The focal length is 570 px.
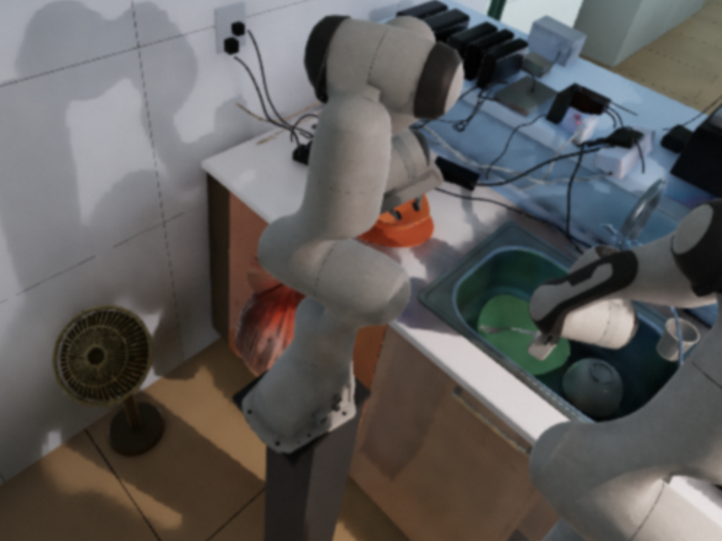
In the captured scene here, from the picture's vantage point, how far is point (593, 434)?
0.71m

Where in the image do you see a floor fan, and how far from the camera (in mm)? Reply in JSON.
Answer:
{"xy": [104, 350], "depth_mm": 1491}

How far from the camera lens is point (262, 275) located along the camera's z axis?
1.46 m

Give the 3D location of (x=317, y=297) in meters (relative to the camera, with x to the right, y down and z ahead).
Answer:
(-0.068, 0.033, 0.882)

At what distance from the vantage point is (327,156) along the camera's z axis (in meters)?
0.71

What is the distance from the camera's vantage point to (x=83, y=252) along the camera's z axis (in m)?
1.47

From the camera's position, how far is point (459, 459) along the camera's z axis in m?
1.38

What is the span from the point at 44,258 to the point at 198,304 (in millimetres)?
657

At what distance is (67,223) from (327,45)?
38.20 inches

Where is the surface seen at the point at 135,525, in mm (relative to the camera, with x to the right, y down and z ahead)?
(-666, 726, 1787)

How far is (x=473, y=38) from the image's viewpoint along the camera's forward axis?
1.54 metres

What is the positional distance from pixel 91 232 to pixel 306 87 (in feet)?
2.46

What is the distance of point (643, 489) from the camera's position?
666mm

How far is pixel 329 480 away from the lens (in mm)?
1365

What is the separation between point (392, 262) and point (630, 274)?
34.9 centimetres
